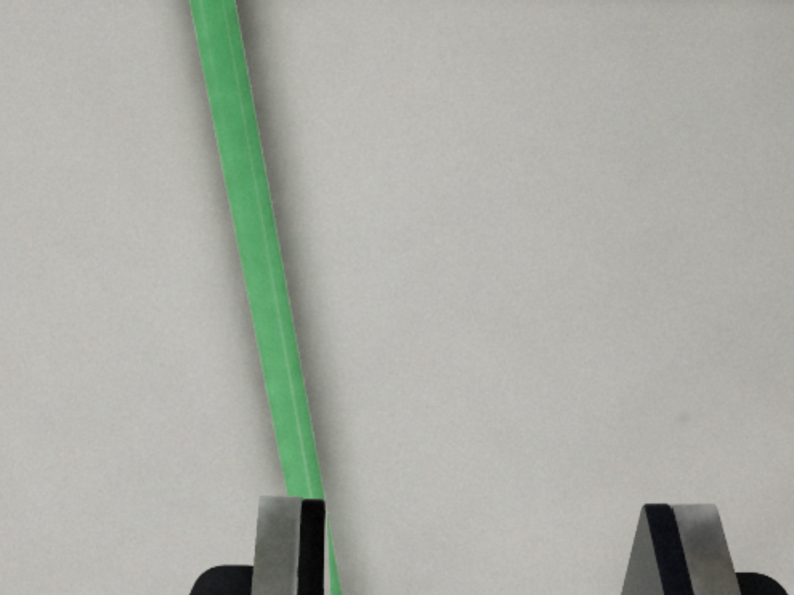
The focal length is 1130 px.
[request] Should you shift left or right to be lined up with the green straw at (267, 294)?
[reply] Left
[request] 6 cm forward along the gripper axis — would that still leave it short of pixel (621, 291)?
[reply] Yep
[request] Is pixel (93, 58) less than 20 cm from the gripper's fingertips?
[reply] Yep
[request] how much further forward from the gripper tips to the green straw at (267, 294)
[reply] About 3.5 in
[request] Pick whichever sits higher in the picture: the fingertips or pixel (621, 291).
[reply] Pixel (621, 291)
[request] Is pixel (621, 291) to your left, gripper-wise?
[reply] Nope
